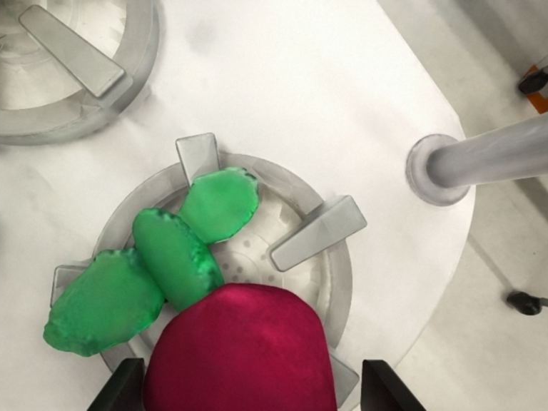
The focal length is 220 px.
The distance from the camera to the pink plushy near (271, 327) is 2.6 inches.
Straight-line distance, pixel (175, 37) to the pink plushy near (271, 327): 5.9 inches.
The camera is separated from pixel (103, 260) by 2.9 inches.
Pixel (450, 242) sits 6.2 inches from the camera.
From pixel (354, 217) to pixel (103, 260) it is 4.2 inches.
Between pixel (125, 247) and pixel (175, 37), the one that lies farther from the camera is pixel (175, 37).
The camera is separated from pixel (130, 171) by 4.2 inches.
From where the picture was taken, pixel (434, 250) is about 6.0 inches away.
